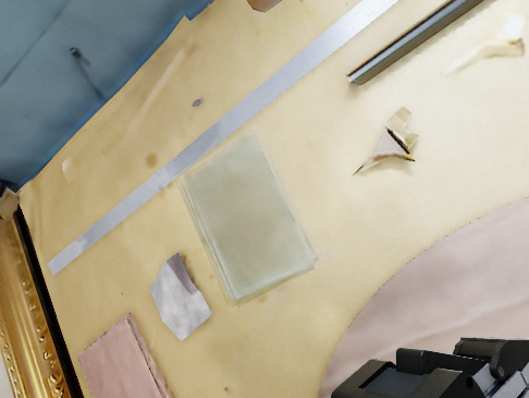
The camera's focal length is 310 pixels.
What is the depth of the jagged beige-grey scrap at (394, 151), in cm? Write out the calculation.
True size ≈ 3.8 cm
Opposite edges: (378, 141), (410, 161)
Apparent size = √((410 - 378)² + (161 - 141)²) = 38 px
Depth = focal length · true size / apparent size = 310 · 3.8 / 38 = 31.0 cm
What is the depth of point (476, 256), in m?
0.295
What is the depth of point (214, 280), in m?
0.421
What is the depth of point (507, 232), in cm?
28.6
